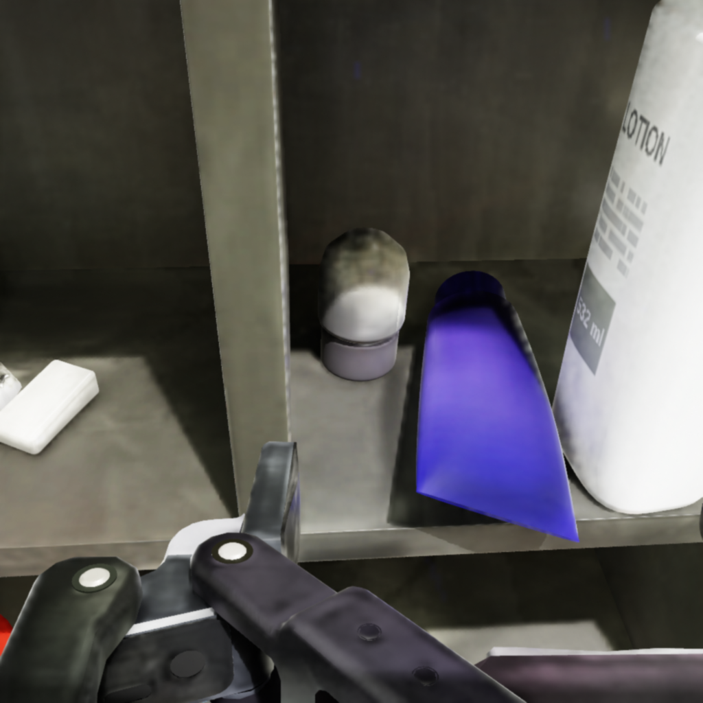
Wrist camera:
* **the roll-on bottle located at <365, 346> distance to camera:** 35cm
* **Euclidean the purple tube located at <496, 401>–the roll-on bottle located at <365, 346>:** 7cm
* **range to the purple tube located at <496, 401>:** 30cm
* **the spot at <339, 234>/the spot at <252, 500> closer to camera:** The spot at <252, 500>
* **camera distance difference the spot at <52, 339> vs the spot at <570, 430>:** 7cm
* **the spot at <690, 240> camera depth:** 22cm
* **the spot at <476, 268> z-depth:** 45cm
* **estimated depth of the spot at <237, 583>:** 10cm
